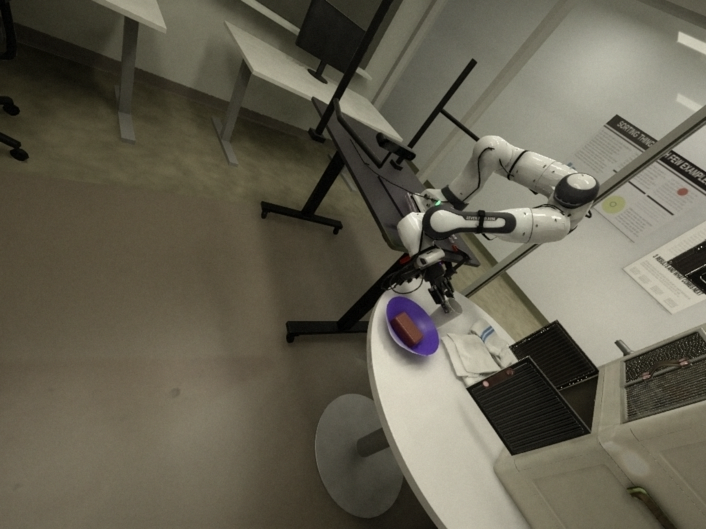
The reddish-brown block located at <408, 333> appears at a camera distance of 85.2 centimeters.
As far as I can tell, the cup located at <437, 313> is 95.9 centimeters from the camera.
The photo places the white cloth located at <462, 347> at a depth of 95.7 centimeters.
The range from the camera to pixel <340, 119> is 101.0 centimeters.
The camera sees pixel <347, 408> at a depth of 144.7 centimeters.
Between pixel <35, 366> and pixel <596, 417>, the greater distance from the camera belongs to pixel <35, 366>.
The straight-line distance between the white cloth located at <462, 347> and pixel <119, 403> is 119.8 centimeters.
